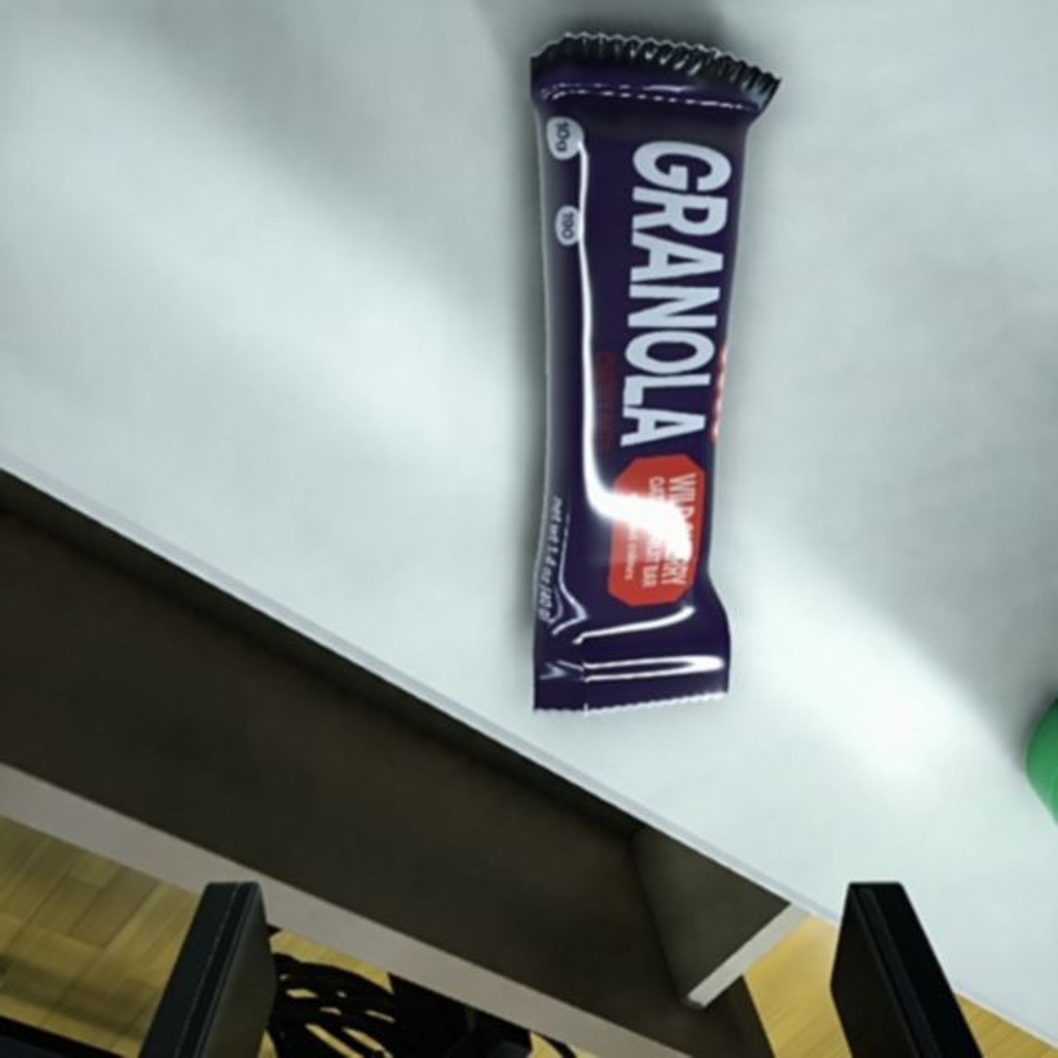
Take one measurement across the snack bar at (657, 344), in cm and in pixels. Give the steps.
True size ≈ 13.9 cm
Endpoints: (657, 42), (657, 705)
Size in pixels = 705 - 42 = 663 px
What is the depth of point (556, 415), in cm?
19.4
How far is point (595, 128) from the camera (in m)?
0.167
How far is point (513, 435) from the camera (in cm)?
20.8
